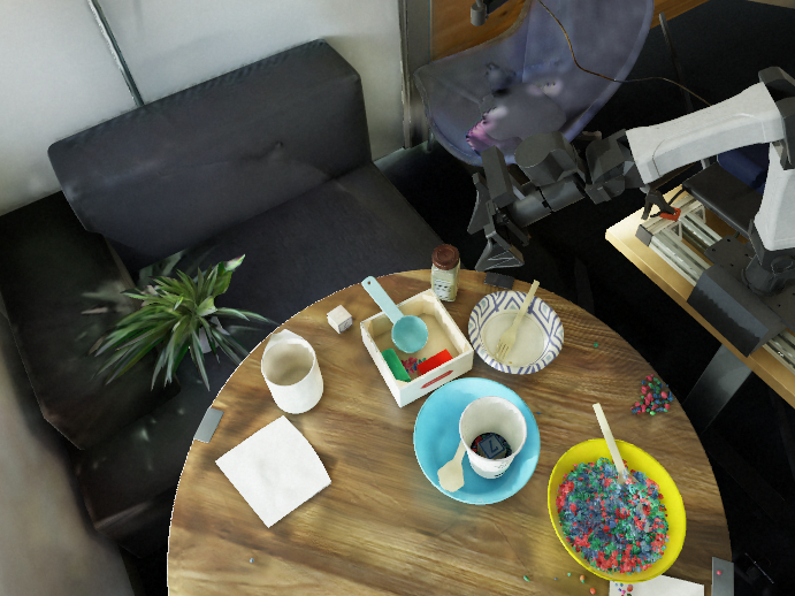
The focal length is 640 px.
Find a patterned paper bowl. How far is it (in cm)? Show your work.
Position in the image: (501, 310)
Opposite edges: (468, 332), (563, 332)
Size in pixels = 563 − 468 = 95 px
Real size ≈ 15.3 cm
Distance from the camera = focal length × real size ÷ size in pixels = 640 × 15.3 ÷ 95 = 103.1 cm
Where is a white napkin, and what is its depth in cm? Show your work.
Position in the image: (282, 456)
Opposite edges: (250, 436), (300, 505)
Size in pixels = √((300 − 250)² + (505 − 436)²) = 85 px
Real size ≈ 12.9 cm
Distance from the camera = focal length × real size ÷ size in pixels = 640 × 12.9 ÷ 85 = 97.1 cm
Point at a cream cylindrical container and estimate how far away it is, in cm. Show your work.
Position in the image: (305, 384)
Opposite edges: (277, 333), (306, 410)
Size in pixels = √((306 − 277)² + (410 − 333)²) = 82 px
Real size ≈ 12.5 cm
Distance from the camera = focal length × real size ÷ size in pixels = 640 × 12.5 ÷ 82 = 97.6 cm
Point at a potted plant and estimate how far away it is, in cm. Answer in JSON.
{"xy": [196, 313], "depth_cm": 167.0}
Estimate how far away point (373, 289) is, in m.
1.04
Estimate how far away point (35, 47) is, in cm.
166.1
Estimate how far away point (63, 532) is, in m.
1.41
